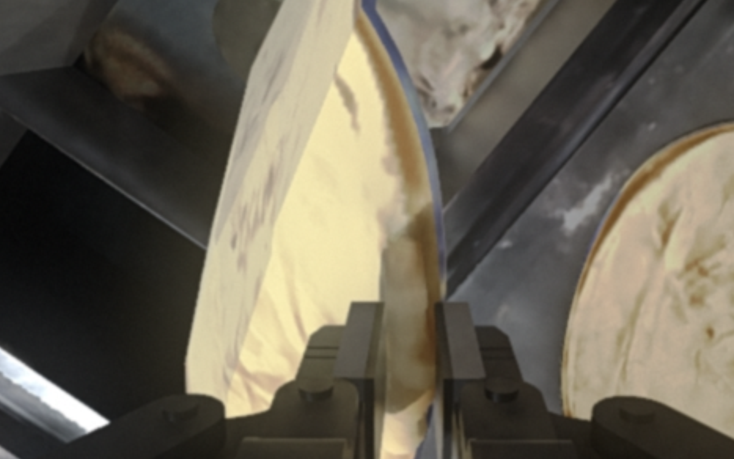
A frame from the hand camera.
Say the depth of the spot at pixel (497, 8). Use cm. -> 64.2 cm.
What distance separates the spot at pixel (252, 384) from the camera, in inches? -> 9.3 in.
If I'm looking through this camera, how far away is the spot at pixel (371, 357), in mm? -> 130 mm.
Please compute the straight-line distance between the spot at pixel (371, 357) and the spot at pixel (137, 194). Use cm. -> 43.0 cm.
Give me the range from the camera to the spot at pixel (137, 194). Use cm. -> 53.1 cm.
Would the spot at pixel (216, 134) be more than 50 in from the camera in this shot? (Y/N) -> N.
